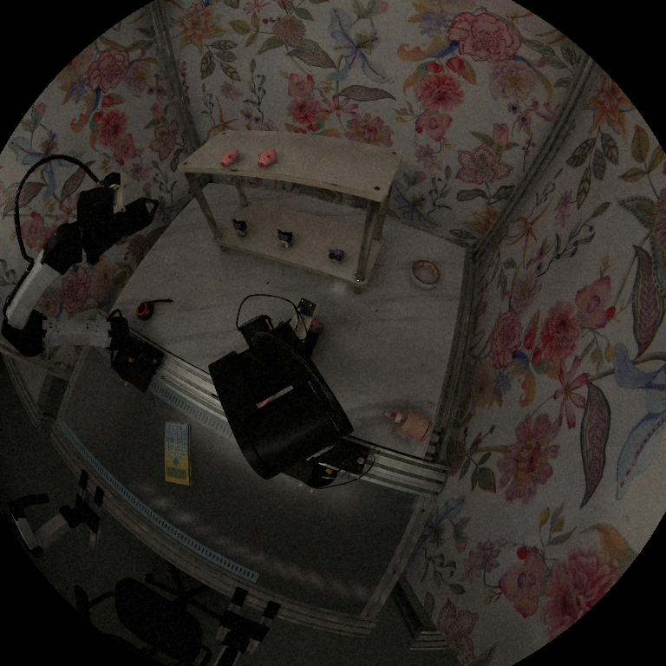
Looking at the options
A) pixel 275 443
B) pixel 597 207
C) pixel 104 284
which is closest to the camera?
pixel 275 443

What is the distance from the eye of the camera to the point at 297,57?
426 millimetres

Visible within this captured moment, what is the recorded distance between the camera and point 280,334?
24.0cm

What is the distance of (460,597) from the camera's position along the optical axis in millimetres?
233

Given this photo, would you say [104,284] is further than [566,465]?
Yes

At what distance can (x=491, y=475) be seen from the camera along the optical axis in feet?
1.212

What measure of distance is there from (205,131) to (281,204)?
474 millimetres

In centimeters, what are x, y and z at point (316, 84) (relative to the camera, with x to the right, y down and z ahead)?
(-4.6, -71.3, 50.4)

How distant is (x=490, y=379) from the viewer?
529 mm

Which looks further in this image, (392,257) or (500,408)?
(392,257)

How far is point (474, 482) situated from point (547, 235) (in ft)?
1.816

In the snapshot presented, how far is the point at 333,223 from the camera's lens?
0.742 m

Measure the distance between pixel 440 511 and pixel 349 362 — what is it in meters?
0.439

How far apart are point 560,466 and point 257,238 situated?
856 mm

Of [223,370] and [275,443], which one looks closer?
[275,443]

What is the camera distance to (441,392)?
61.9cm

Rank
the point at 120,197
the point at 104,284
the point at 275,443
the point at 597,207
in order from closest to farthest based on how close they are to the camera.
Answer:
the point at 275,443 → the point at 597,207 → the point at 120,197 → the point at 104,284

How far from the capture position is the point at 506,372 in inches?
18.54

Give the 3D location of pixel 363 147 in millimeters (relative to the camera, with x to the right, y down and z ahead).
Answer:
(67, -405, 467)

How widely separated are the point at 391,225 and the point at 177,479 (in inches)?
39.37

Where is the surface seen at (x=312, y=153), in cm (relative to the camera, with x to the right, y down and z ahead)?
(-4.3, -37.6, 45.3)

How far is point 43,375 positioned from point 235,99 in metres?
1.307

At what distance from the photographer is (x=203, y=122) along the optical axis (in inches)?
27.03
